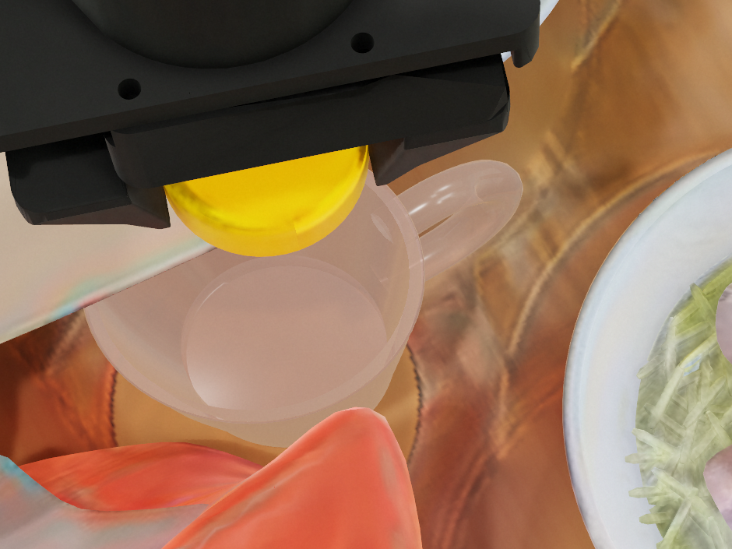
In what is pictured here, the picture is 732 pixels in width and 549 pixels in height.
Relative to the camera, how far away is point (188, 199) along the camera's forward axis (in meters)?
0.514

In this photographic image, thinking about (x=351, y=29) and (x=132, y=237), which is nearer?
(x=351, y=29)

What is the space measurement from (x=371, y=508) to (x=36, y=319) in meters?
0.106

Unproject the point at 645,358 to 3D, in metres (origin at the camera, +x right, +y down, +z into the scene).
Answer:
(0.073, 0.022, 0.655)

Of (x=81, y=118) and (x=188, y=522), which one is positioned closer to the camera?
(x=81, y=118)

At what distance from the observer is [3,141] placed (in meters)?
0.421

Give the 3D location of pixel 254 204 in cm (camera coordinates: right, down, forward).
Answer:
(-2.3, -1.4, 51.3)

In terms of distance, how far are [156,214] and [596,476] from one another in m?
0.179

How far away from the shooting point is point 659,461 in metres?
0.640

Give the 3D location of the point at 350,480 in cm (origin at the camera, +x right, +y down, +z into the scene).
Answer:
(-0.3, 4.4, 53.5)

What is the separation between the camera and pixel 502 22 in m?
0.423

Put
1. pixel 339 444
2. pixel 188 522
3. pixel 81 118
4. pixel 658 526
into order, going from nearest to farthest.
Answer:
pixel 81 118
pixel 339 444
pixel 188 522
pixel 658 526

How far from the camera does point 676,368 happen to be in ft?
2.115

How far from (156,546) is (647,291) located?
149 mm

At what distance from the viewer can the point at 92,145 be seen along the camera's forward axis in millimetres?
450

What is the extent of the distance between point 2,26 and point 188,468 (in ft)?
0.738

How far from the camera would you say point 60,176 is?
0.448 m

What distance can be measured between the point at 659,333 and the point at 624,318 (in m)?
0.015

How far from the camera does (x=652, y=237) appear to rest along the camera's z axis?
64.4 centimetres

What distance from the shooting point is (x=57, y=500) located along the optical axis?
61.5 centimetres

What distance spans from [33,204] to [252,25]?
2.39 inches

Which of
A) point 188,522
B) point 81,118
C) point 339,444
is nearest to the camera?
point 81,118
